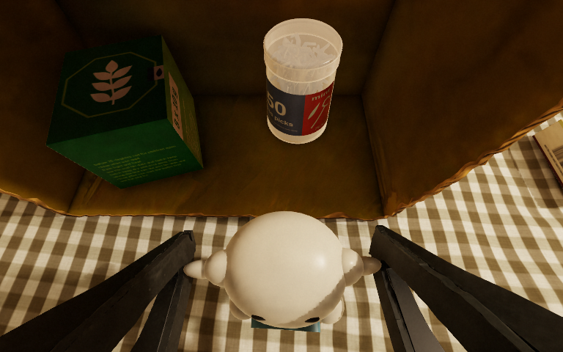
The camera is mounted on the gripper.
Query: For a two-finger grasp, how wide is the floss pick jar?
Result: Maybe 5.4cm.
Query: How far is the white toy located at (304, 254) to the green box located at (110, 119)?
Result: About 15.9cm apart.
